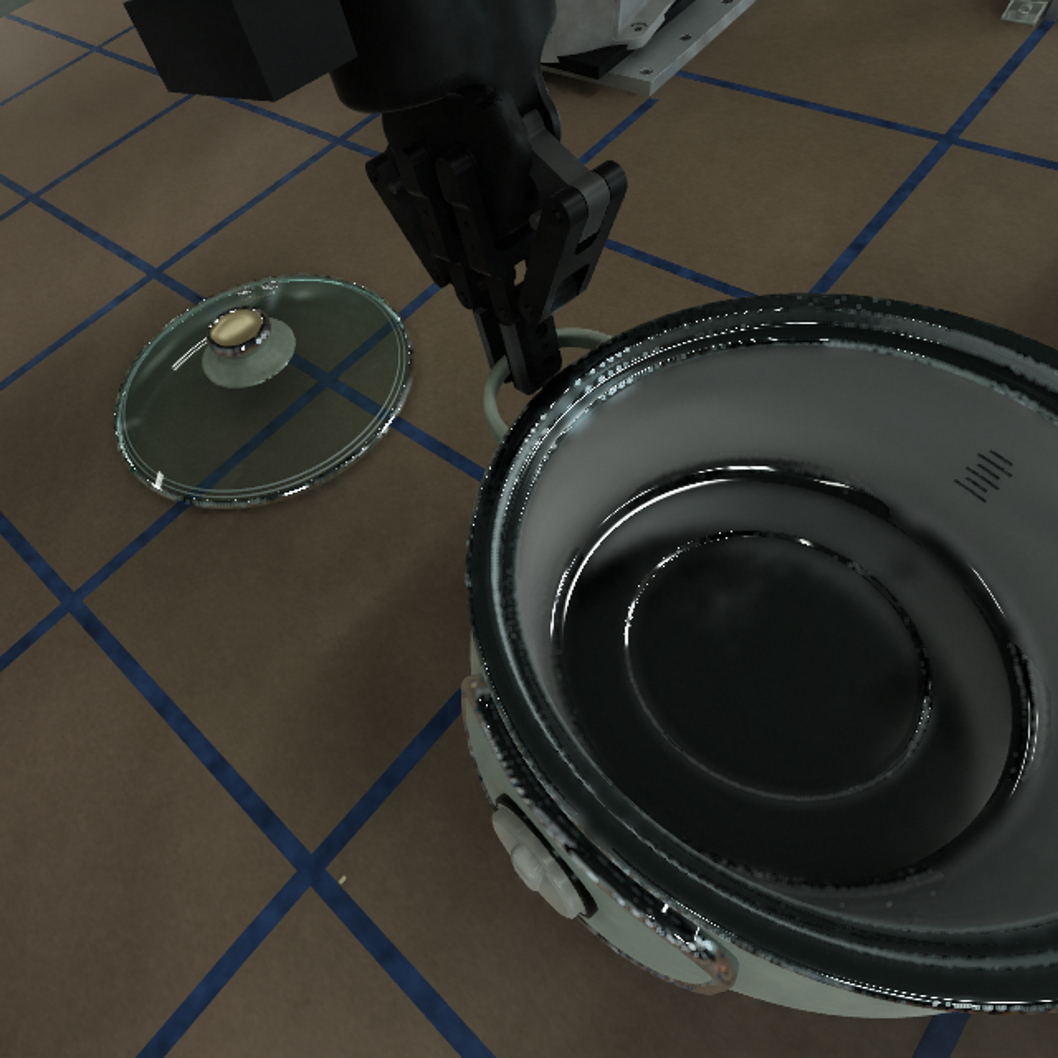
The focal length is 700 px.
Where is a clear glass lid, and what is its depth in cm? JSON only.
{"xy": [339, 349], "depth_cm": 51.6}
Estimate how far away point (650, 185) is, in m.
0.600
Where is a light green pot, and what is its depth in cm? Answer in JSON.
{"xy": [863, 531], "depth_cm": 31.1}
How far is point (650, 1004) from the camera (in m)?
0.303
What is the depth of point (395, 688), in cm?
39.7
